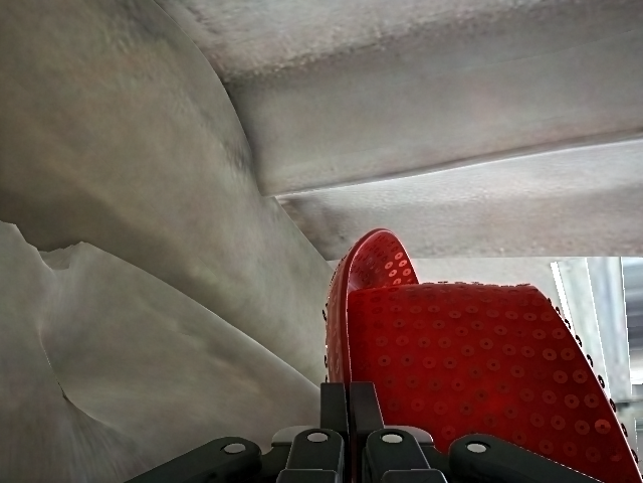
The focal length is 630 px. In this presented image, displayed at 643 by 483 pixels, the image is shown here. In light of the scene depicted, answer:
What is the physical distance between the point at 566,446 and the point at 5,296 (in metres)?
0.175

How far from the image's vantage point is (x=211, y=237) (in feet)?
1.134

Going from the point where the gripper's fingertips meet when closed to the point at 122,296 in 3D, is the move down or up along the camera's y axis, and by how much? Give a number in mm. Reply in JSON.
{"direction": "up", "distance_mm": 29}

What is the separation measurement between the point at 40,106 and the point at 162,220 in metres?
0.087

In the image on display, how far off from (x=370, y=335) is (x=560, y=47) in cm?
18.9

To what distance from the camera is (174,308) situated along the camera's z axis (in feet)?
0.945

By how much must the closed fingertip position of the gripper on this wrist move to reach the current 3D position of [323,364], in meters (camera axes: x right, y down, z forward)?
(-0.007, 0.040, 0.284)

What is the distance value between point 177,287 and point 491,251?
9.61 inches

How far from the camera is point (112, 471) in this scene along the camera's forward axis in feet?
0.527

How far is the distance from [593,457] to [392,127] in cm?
21.5

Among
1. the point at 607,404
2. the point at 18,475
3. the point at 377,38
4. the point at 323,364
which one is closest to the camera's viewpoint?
the point at 18,475

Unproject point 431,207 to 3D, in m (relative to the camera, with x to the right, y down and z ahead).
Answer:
(0.081, -0.025, 0.466)

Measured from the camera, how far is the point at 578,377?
0.215 metres

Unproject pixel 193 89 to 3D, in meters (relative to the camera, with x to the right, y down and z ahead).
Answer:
(-0.065, -0.077, 0.321)

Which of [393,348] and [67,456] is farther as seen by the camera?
[393,348]

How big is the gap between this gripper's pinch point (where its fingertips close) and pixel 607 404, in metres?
0.090

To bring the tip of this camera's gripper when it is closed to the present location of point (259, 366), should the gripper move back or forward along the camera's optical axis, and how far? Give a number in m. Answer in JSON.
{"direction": "forward", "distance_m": 0.099}

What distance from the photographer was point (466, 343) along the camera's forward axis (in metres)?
0.228

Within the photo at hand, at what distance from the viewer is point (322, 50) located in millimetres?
360

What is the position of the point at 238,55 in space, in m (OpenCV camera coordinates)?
(-0.049, -0.109, 0.372)

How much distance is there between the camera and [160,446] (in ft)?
0.576

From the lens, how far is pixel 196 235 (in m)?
0.335

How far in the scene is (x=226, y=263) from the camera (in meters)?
0.362

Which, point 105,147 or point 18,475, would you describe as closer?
point 18,475

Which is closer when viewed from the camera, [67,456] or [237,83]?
[67,456]

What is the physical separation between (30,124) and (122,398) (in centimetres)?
11.8

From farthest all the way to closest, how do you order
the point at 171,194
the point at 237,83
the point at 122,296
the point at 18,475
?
the point at 237,83, the point at 171,194, the point at 122,296, the point at 18,475
